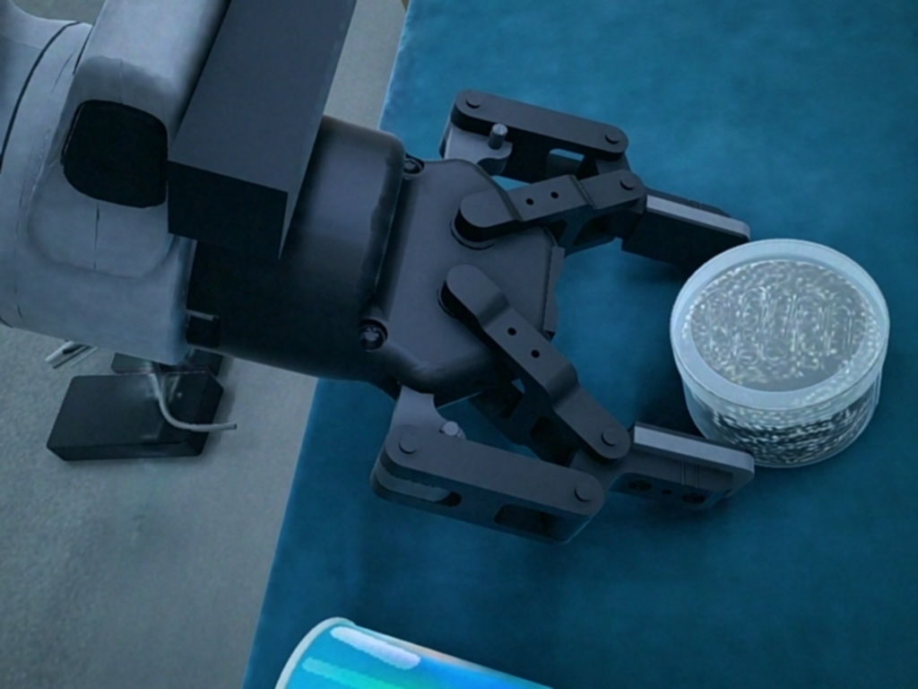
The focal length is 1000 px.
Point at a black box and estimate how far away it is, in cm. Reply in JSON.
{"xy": [105, 407], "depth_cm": 136.2}
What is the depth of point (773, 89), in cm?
38.5
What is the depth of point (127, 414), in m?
1.343
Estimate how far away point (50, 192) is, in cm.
23.3
